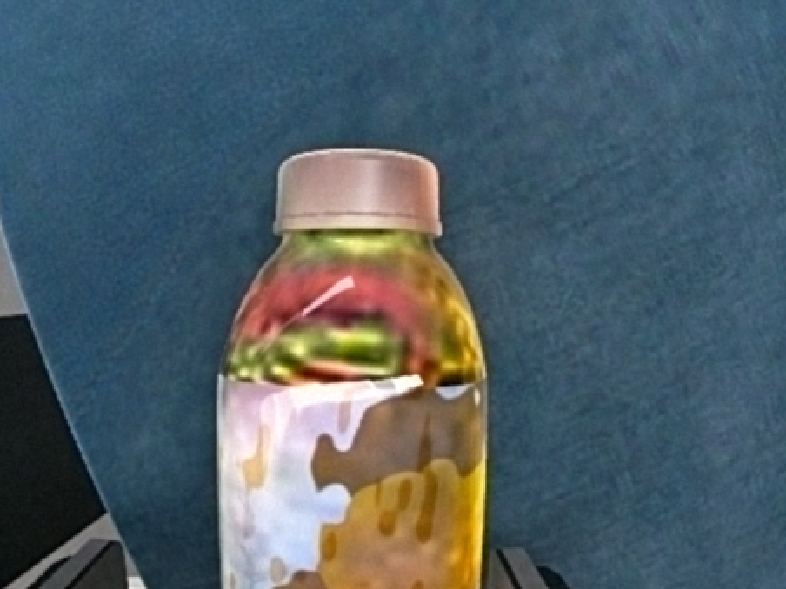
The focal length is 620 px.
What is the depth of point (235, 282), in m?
0.18
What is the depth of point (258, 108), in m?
0.17
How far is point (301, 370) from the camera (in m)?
0.12
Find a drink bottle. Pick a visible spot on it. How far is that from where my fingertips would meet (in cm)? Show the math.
Where the fingertips would meet: pixel (304, 576), depth ≈ 13.9 cm
Drink bottle: pixel (348, 419), depth ≈ 11.5 cm
Ahead = object depth - fingertip depth = 11.5 - 13.9 = -2.4 cm
Right of the fingertips ≈ 1.1 cm
Down from the fingertips ≈ -4.3 cm
Total distance = sqrt(ahead^2 + right^2 + down^2) = sqrt((-2.4)^2 + 1.1^2 + (-4.3)^2) = 5.0 cm
